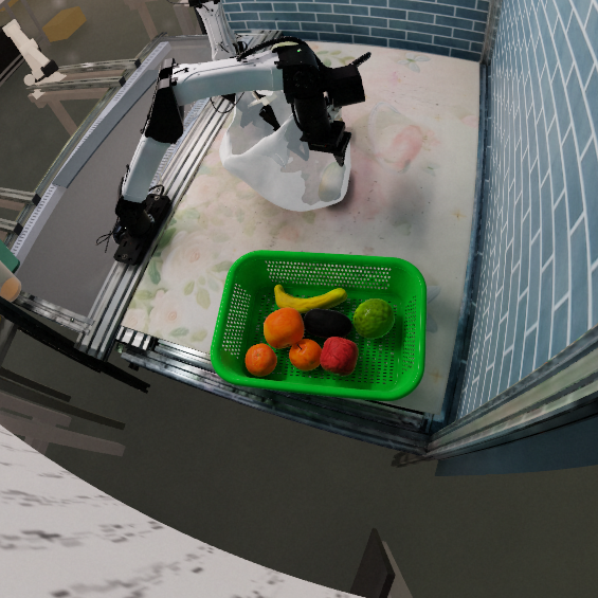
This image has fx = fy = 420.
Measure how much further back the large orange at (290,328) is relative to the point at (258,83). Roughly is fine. My estimate is 13 centimetres.
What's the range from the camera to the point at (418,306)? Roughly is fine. Looks like 72 centimetres.
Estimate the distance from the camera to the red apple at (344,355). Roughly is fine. 73 centimetres.
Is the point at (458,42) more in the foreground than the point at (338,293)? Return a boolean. False
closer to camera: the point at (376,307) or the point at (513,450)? I'd say the point at (513,450).
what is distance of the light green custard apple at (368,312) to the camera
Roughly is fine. The depth is 75 centimetres.
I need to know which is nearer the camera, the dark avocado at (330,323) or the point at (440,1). The dark avocado at (330,323), by the look of it.
